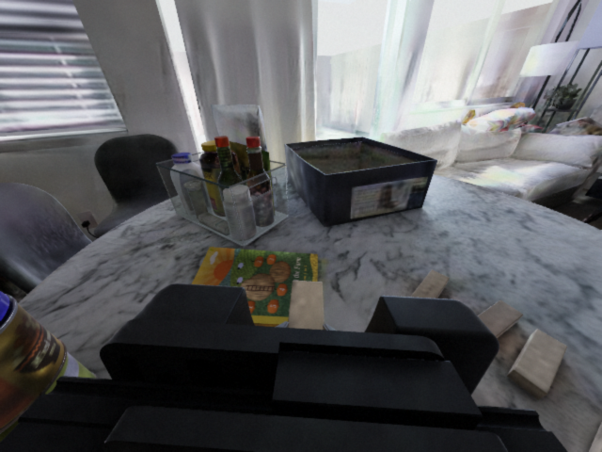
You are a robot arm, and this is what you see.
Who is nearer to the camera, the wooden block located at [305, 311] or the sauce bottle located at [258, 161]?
The wooden block.
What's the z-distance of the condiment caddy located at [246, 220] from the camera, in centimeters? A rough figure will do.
40 centimeters.
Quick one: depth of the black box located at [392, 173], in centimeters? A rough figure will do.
45 centimeters.
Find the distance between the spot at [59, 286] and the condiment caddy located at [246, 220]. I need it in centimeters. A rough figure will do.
31 centimeters.
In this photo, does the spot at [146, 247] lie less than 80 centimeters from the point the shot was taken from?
Yes.
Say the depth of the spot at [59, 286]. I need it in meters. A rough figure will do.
0.34 meters.
